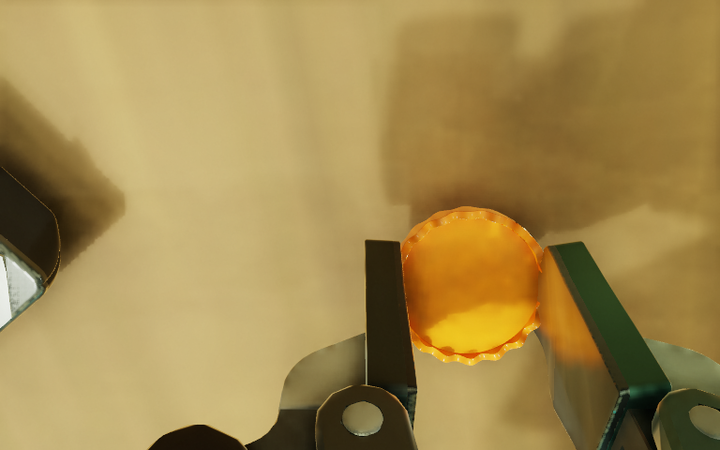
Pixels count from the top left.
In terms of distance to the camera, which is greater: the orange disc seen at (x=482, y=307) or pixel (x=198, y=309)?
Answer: pixel (x=198, y=309)
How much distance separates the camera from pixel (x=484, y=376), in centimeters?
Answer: 15.3
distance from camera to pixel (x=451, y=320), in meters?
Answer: 0.112
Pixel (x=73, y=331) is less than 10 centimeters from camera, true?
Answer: Nope.
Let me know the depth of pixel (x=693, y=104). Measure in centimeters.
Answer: 12.4
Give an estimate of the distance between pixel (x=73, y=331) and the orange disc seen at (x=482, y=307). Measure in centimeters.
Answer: 10.9
